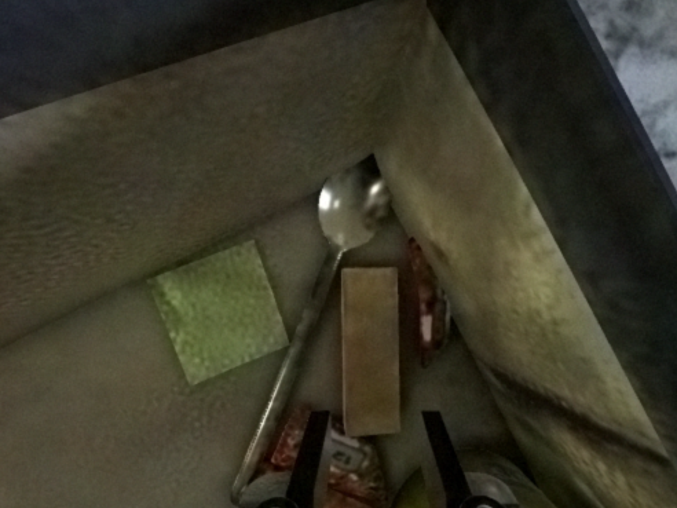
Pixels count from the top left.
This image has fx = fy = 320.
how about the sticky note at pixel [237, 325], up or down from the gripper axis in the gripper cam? up
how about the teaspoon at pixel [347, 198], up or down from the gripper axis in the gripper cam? up
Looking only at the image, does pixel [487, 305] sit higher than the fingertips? yes
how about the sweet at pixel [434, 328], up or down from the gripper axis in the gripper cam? up
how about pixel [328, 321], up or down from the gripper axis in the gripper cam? up
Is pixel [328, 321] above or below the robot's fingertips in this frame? above
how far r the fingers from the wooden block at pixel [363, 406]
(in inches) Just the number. 0.8
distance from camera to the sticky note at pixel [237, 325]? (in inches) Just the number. 5.7
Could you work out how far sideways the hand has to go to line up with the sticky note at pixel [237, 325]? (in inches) 2.4 to the left
